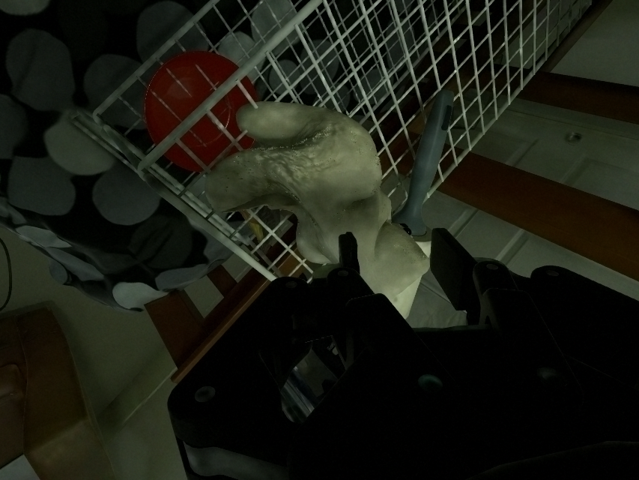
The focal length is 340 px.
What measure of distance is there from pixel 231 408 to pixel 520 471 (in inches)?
2.13

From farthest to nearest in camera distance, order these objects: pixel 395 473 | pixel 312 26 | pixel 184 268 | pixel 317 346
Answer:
pixel 317 346 → pixel 184 268 → pixel 312 26 → pixel 395 473

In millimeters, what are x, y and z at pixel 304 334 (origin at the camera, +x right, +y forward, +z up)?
(-5, 118, -32)

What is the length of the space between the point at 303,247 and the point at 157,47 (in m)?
0.373

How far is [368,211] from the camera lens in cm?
22.8

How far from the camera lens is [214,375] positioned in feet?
0.263

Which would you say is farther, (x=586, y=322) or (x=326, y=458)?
(x=586, y=322)

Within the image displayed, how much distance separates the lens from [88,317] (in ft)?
4.700

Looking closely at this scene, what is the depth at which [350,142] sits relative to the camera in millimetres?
209

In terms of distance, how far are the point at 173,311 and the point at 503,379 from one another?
0.716 metres

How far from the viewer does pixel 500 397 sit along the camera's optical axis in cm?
7.2

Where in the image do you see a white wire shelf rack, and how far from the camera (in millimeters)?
(183,29), 354 millimeters

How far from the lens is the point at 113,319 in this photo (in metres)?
1.505

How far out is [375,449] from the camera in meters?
0.063

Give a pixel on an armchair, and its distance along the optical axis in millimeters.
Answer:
(60, 415), 905 millimeters

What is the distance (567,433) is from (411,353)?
3.2 centimetres

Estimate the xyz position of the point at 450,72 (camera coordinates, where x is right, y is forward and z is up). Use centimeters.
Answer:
(28.4, 73.4, 36.2)

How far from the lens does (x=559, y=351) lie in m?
0.076
